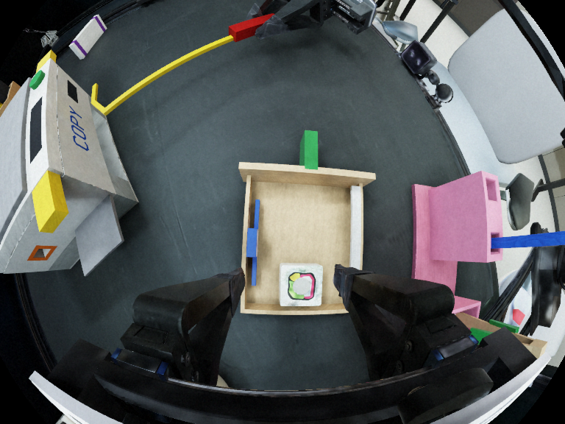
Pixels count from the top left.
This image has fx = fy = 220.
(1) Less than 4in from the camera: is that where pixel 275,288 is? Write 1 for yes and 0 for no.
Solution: 0
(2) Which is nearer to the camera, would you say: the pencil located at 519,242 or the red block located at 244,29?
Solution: I'd say the pencil.
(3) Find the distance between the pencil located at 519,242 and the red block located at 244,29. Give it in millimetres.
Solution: Around 325mm.
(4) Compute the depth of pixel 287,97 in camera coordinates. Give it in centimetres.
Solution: Roughly 23.5cm.
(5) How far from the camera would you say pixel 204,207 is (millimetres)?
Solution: About 211mm from the camera.
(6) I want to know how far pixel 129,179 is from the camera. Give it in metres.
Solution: 0.208m or so.
